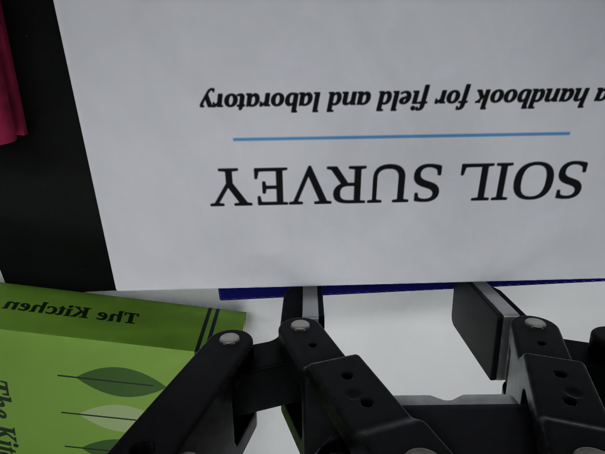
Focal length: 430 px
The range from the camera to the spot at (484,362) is 0.14 m.
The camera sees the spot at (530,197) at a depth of 0.13 m.
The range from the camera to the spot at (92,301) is 0.27 m.
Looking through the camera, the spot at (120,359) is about 0.25 m away.
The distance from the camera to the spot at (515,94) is 0.12 m.
